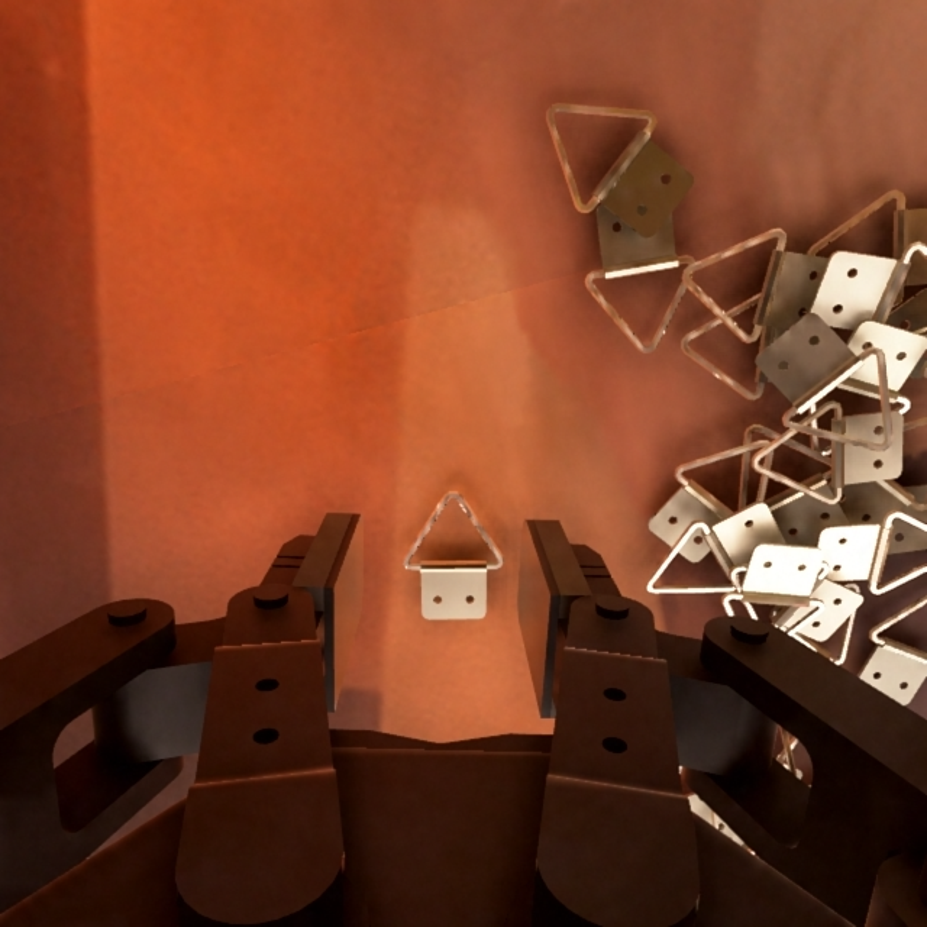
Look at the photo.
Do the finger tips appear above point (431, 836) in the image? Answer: Yes.
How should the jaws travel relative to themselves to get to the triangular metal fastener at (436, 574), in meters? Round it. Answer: The fingertips need to go 0.00 meters to the left, 0.01 meters down and 0.02 meters forward.
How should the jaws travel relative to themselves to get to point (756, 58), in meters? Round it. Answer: The fingertips need to go 0.06 meters to the right, 0.10 meters up and 0.02 meters forward.
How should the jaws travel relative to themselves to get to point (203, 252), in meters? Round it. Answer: The fingertips need to go 0.05 meters to the left, 0.06 meters up and 0.02 meters forward.
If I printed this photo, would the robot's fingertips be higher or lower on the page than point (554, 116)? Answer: In the photo, the robot's fingertips appear lower than point (554, 116).
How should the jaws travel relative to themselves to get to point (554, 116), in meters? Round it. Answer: The fingertips need to go 0.02 meters to the right, 0.08 meters up and 0.02 meters forward.
